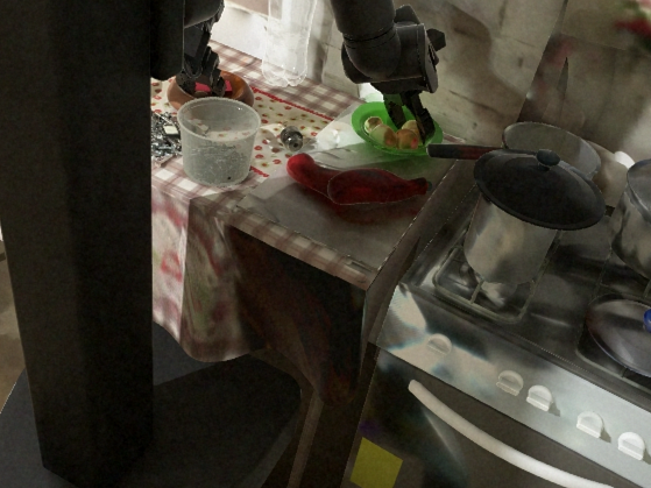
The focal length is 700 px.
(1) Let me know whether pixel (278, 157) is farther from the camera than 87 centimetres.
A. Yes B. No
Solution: A
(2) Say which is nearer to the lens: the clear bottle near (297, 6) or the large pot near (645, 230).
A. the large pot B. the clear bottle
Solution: A
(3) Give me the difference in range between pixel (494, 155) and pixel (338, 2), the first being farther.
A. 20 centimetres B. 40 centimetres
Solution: A
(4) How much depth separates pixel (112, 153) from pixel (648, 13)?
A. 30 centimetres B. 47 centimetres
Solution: A
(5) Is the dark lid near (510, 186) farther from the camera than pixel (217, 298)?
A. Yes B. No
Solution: B
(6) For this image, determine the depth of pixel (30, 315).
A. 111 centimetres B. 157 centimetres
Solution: A
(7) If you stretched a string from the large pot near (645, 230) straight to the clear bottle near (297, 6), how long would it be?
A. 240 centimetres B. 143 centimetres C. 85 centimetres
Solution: C
